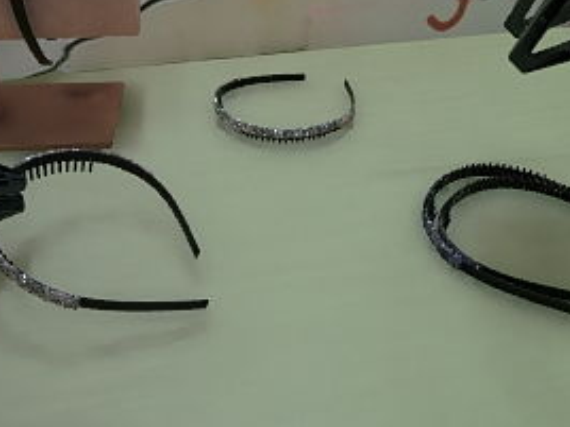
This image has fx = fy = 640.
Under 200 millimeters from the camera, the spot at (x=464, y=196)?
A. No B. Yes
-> A
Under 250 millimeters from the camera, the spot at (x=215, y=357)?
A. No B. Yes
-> A
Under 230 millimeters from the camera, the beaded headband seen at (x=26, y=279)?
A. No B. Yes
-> A
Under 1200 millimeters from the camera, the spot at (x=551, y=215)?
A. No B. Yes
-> B
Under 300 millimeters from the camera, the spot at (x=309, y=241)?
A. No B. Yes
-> A
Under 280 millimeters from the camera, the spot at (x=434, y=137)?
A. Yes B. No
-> B
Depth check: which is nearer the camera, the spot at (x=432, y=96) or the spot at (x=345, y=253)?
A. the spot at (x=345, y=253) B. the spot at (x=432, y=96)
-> A
